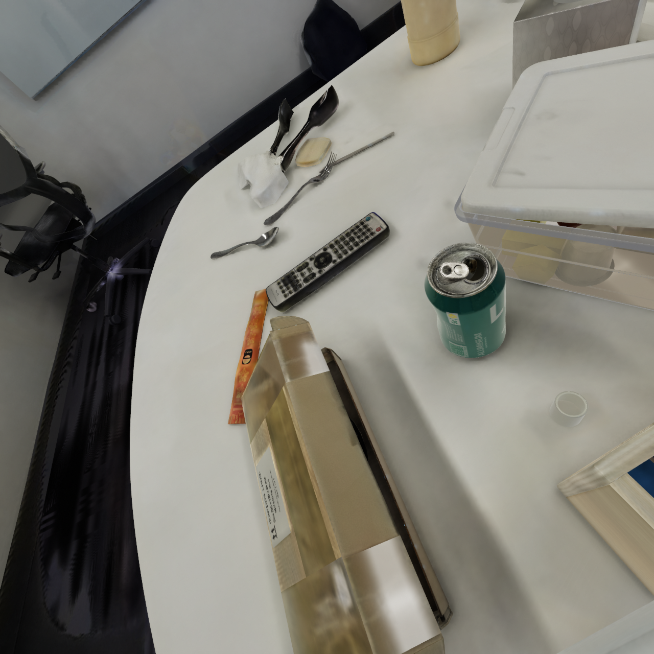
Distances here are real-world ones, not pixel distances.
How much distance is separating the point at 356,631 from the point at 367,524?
0.06 meters

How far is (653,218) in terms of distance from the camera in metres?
0.23

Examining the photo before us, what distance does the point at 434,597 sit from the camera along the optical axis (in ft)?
0.80

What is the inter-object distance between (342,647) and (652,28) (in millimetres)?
742

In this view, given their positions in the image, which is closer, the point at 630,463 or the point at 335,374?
the point at 630,463

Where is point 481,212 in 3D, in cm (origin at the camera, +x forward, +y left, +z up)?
(29.9, -14.0, 10.4)

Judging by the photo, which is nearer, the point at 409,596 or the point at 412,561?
the point at 409,596

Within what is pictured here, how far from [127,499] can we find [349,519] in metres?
1.62

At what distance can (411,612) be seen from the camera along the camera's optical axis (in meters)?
0.20

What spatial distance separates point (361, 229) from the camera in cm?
48.2

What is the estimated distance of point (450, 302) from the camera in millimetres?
267

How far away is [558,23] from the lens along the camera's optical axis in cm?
36.2

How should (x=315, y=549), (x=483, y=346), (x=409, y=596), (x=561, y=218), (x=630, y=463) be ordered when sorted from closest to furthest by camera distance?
(x=630, y=463), (x=409, y=596), (x=315, y=549), (x=561, y=218), (x=483, y=346)

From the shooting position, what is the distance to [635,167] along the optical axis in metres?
0.25

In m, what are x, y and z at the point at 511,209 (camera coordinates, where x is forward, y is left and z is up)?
(0.280, -0.157, 0.100)

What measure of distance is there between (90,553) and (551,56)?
2.06m

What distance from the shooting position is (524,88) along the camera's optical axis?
337mm
